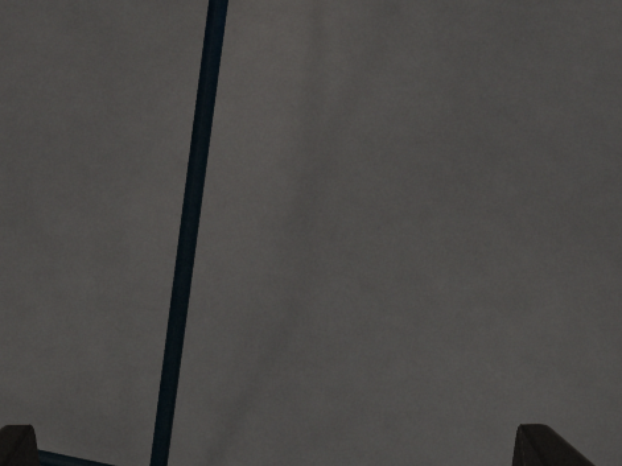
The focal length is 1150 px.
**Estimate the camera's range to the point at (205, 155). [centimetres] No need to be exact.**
77 centimeters

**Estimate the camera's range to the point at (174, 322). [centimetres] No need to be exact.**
80 centimeters

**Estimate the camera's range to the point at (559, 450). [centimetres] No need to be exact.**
11 centimeters

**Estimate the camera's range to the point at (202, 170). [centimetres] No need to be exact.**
77 centimeters

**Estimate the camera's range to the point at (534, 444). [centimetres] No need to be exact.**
11 centimeters

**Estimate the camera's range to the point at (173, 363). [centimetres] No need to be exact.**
81 centimeters

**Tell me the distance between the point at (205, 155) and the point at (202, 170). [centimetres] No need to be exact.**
1 centimeter

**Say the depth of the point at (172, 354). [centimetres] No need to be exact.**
81 centimeters

